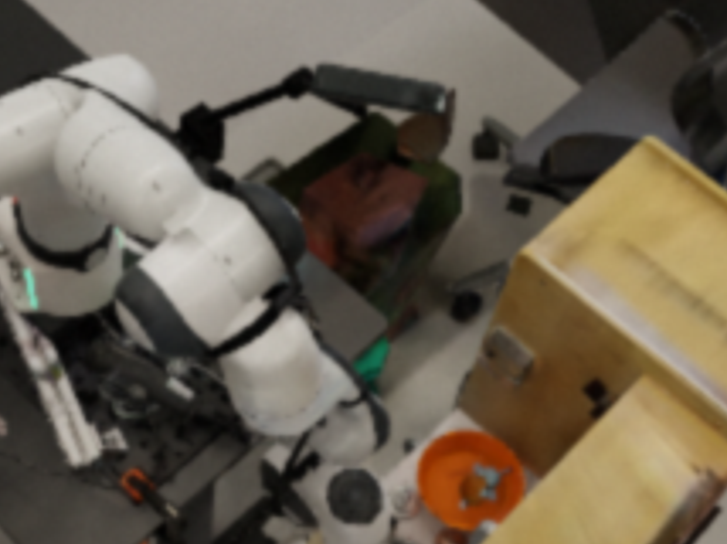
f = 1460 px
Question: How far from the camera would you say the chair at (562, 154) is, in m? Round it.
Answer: 2.3m

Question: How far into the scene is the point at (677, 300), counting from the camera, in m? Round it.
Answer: 1.9m

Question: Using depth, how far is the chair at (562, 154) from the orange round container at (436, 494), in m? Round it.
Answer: 0.6m

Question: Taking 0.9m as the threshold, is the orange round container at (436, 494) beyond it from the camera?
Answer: Yes

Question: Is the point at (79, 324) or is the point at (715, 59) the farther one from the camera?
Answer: The point at (715, 59)

